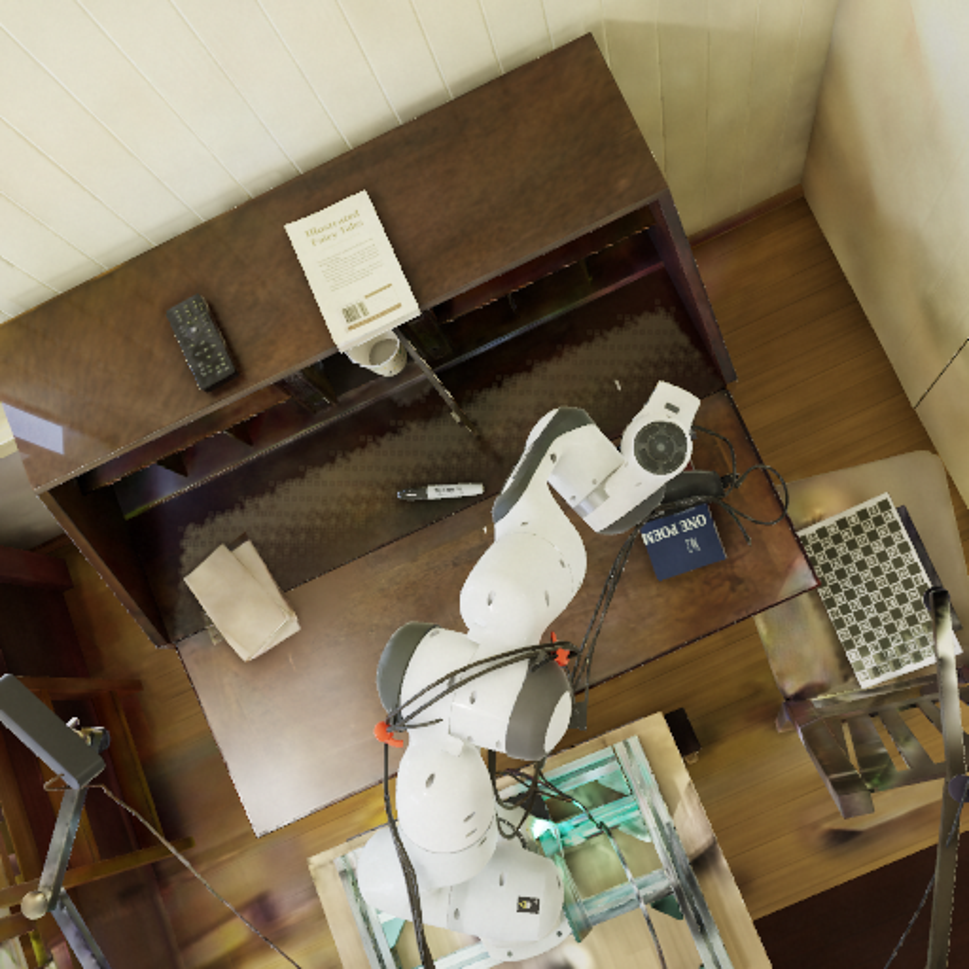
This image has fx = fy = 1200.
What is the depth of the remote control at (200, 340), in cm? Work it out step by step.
Actual span ≈ 13.9 cm
Edge pixels: (182, 301), (222, 385)
Apparent span = √((222 - 182)² + (385 - 301)²) = 93 px
Distance = focal length · actual span / apparent span = 1200 · 13.9 / 93 = 179.4 cm
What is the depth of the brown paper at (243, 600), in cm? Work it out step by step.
Actual span ≈ 18.4 cm
Edge pixels: (212, 552), (273, 647)
Apparent span = √((273 - 212)² + (647 - 552)²) = 113 px
Distance = focal length · actual span / apparent span = 1200 · 18.4 / 113 = 195.4 cm
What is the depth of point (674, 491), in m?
1.681
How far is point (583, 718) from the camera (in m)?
1.724
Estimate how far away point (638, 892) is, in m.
1.766
